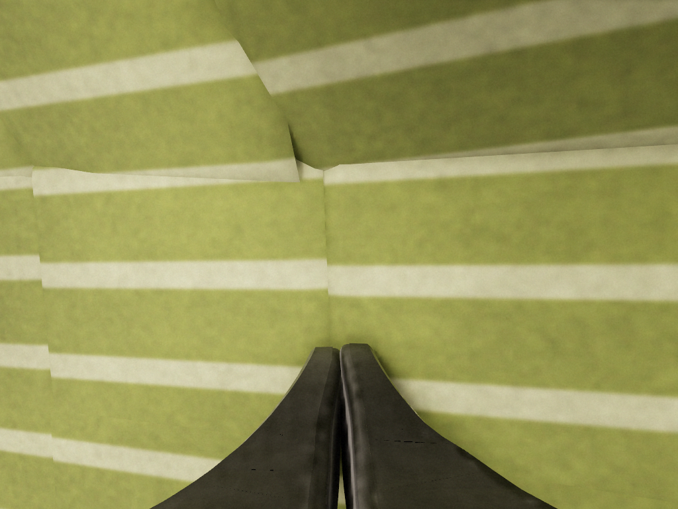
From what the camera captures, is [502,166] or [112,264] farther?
[112,264]

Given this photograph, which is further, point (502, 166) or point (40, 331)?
point (40, 331)

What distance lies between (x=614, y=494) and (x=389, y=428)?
59 mm

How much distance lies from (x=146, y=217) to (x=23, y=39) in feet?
0.163

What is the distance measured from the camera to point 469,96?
0.095m

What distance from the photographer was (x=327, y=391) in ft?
0.293

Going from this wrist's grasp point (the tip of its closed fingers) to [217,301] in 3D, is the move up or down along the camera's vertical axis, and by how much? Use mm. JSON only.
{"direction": "up", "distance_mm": 18}

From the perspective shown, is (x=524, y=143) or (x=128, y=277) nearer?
(x=524, y=143)

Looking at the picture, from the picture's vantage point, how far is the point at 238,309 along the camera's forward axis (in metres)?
0.123

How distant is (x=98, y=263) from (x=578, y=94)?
12.0cm

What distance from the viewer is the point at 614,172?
3.76 inches

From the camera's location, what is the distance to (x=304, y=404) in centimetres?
8.4

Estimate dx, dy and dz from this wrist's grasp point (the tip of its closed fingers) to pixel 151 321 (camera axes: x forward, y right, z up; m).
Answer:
(0.015, -0.050, 0.012)

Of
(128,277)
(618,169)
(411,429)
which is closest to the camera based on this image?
(411,429)

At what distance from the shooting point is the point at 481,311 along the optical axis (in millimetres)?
106

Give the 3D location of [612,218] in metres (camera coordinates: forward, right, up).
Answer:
(0.096, 0.053, 0.007)

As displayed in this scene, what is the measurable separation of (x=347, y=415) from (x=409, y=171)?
0.172 feet

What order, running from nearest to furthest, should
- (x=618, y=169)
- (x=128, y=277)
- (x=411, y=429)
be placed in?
(x=411, y=429)
(x=618, y=169)
(x=128, y=277)

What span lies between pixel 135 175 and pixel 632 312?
11.8cm

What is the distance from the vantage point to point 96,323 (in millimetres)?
136

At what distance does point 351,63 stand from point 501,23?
1.10 inches

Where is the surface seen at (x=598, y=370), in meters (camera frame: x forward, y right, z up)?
(0.100, 0.052, -0.023)

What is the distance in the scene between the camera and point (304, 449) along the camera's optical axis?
0.231 ft

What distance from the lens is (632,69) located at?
8.5 cm

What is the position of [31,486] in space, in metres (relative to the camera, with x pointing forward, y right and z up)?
(0.148, -0.091, -0.069)

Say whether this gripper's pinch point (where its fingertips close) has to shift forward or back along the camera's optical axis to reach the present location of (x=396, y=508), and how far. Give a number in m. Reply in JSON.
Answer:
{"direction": "back", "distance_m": 0.064}

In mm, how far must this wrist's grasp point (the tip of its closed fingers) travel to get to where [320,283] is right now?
23
